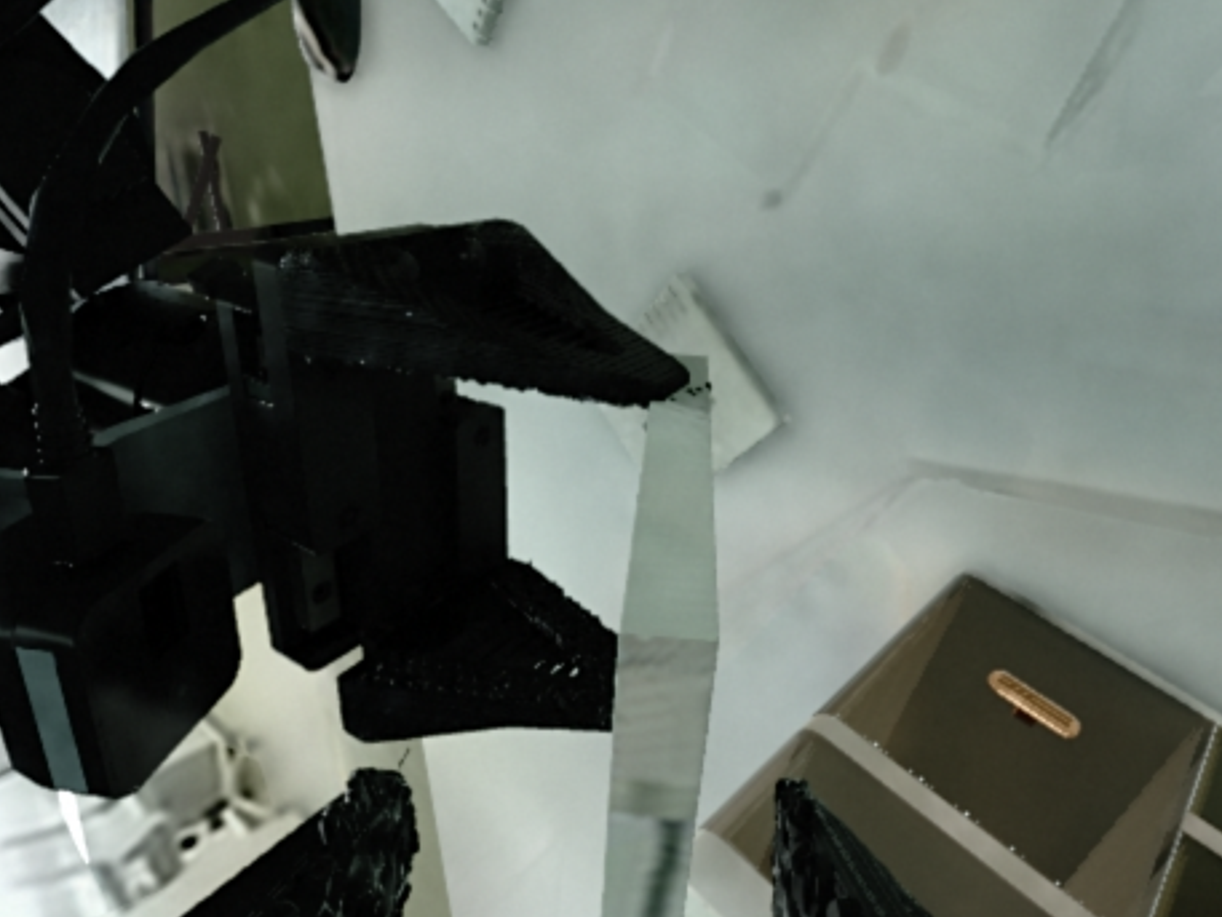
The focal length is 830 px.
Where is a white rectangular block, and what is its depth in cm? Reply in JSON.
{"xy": [635, 878], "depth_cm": 11.0}
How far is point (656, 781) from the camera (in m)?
0.102
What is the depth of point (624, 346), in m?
0.170
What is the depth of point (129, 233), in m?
0.220
